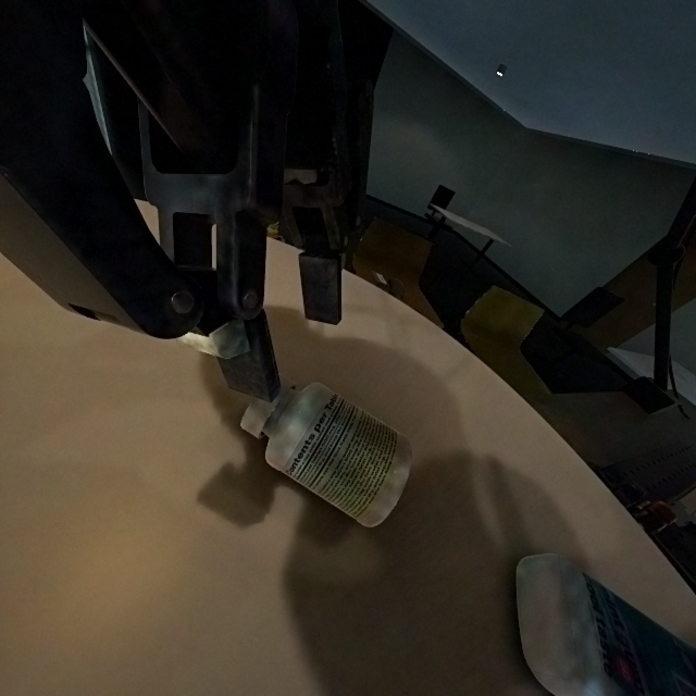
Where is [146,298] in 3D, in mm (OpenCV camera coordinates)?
(-35, -9, 42)

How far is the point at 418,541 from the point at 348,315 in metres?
0.224

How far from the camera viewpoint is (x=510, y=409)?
296 millimetres

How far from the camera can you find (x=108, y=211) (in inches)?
1.38

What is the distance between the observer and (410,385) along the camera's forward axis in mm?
258

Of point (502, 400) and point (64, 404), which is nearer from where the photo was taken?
point (64, 404)

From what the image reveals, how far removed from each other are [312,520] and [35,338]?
0.210 metres

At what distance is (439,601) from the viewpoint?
14.1 cm

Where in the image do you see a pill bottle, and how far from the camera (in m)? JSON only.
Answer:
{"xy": [330, 454], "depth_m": 0.125}

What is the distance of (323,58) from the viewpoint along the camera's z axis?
6.5 cm

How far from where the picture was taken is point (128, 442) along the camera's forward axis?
0.138 metres

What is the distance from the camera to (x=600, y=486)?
0.856 feet

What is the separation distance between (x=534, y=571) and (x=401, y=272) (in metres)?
1.326

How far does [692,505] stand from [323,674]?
1.834 ft

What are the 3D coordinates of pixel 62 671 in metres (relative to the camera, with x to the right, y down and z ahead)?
(-0.102, 0.116, 0.087)

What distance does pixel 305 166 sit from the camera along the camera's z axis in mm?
79

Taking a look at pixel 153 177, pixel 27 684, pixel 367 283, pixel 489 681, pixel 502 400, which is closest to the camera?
pixel 153 177

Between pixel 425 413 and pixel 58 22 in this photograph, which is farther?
pixel 425 413
